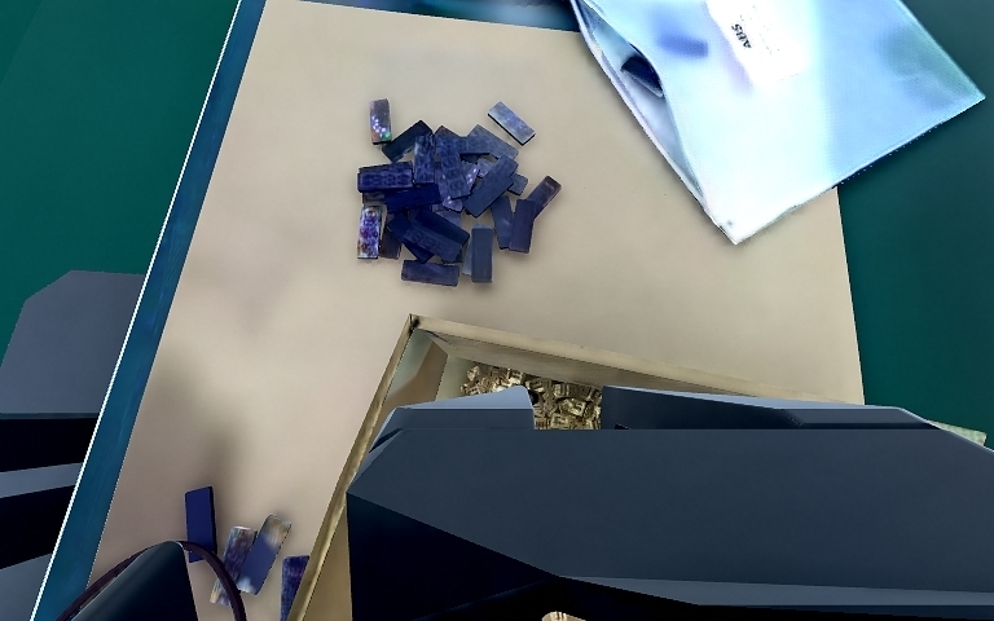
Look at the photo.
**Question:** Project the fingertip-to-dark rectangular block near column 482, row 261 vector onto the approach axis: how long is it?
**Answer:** roughly 0.080 meters

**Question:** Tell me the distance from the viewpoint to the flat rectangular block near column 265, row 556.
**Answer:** roughly 0.165 meters

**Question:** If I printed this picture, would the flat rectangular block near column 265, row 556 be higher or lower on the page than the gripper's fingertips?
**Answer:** lower

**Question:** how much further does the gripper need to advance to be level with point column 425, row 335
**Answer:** roughly 0.015 meters

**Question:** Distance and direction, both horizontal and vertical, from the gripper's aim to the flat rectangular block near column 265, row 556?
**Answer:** left by 0.114 meters / down by 0.078 meters

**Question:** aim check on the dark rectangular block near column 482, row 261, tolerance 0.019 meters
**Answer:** no

